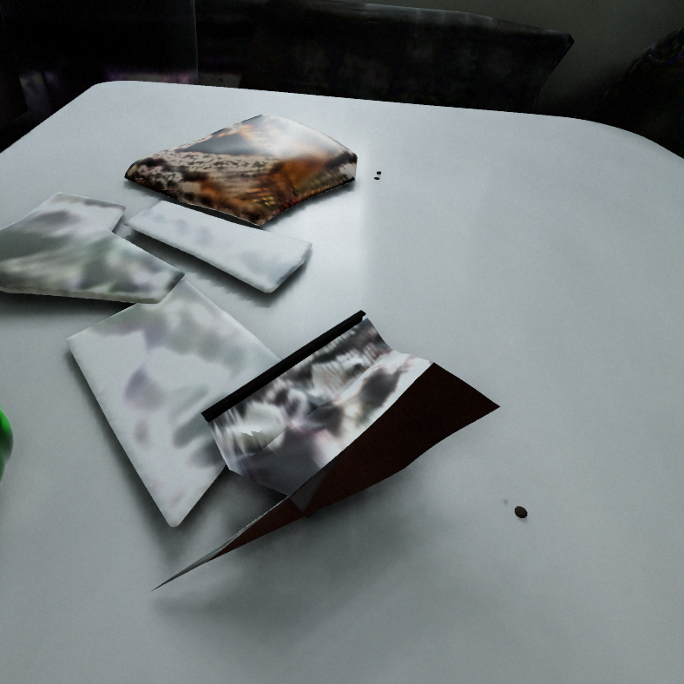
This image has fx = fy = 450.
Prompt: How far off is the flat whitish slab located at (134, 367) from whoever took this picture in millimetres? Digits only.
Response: 218

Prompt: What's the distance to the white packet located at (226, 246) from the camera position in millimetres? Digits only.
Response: 307

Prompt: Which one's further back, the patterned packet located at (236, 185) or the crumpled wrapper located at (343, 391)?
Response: patterned packet

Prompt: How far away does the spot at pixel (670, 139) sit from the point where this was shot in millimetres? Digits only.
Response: 1067

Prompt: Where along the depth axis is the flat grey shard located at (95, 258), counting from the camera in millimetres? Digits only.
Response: 276

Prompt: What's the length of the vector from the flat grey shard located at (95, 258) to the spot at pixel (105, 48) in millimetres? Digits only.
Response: 721

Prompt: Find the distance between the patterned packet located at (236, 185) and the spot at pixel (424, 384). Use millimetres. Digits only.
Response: 253

